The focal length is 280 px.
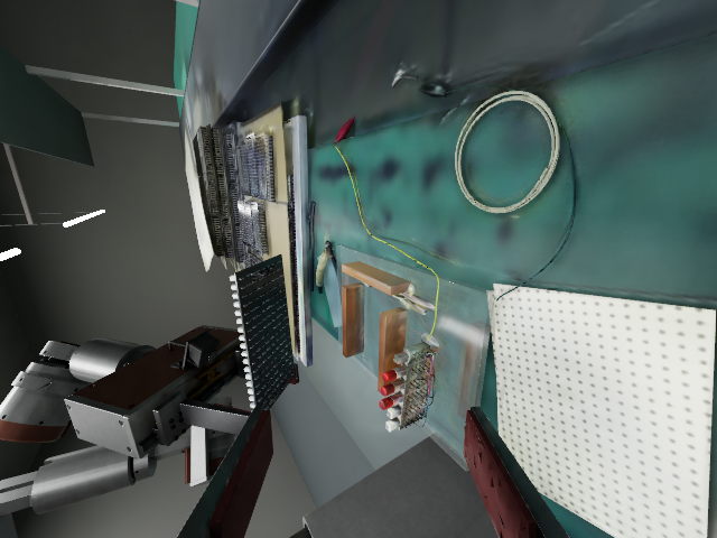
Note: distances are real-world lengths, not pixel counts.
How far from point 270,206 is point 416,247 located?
1.512 ft

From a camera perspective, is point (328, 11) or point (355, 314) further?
point (328, 11)

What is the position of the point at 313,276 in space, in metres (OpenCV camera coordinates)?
(-0.095, 0.015, 0.592)

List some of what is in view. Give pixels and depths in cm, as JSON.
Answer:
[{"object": "white dotted sheet", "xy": [584, 385], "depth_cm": 19.9}, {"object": "tray", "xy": [297, 166], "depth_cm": 53.5}, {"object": "clear rectangular board", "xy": [429, 333], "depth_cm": 29.4}]

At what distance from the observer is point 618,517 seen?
193 millimetres

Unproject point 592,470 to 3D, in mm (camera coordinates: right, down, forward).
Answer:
(167, 144, 202)

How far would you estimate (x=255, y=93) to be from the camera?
0.792 metres

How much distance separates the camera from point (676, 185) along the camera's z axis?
15.3 cm

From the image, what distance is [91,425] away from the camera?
249 mm

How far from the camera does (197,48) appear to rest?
4.310 ft

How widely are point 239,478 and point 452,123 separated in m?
0.294

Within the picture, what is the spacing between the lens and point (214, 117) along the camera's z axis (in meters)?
1.199

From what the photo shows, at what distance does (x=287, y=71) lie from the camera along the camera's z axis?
0.590 m

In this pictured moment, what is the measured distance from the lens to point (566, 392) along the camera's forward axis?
0.687ft

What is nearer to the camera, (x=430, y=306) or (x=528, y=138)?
(x=528, y=138)

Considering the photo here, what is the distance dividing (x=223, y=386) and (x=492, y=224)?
1.083 ft

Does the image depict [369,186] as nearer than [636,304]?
No

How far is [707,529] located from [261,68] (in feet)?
2.856
